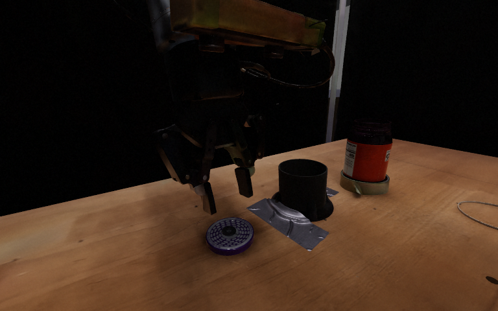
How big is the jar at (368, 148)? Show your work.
Physical size ~ 12.3 cm
Endpoints: (364, 182), (372, 119)
Apparent size = sqrt((372 - 364)**2 + (182 - 119)**2) = 64 px
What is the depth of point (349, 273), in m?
0.21
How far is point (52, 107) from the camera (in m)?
0.51
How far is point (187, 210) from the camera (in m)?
0.33
